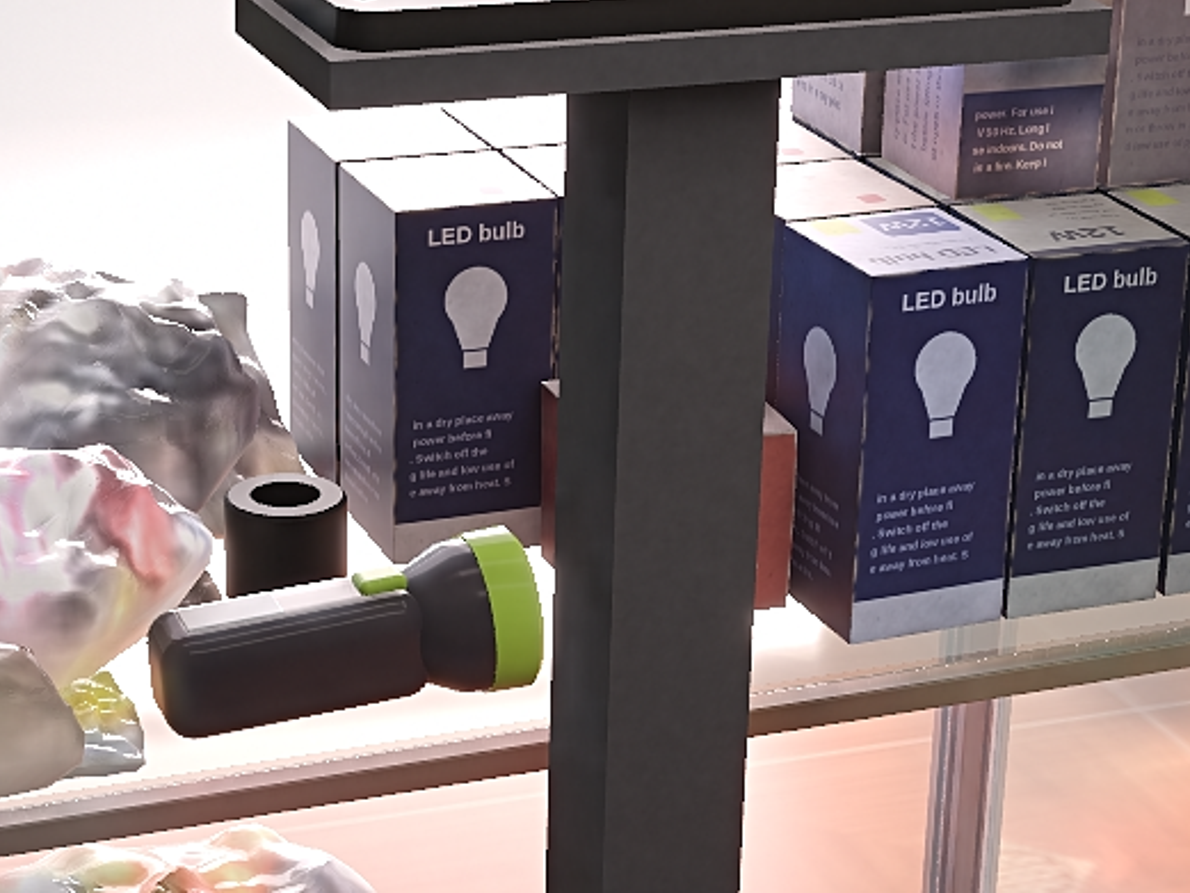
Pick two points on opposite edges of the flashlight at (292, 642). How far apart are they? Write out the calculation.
Physical size ≈ 15.2 cm
Opposite edges: (149, 666), (541, 601)
Size in the image = √((541 − 149)² + (666 − 601)²) = 397 px
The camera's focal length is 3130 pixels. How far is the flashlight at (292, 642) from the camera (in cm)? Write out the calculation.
Depth = focal length × physical size / size in the image = 3130 × 15.2 / 397 = 119.8 cm
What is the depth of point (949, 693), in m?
1.284
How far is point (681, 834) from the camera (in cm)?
86.5
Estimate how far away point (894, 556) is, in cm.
129.2
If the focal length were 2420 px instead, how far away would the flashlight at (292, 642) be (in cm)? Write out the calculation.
Depth = focal length × physical size / size in the image = 2420 × 15.2 / 397 = 92.7 cm
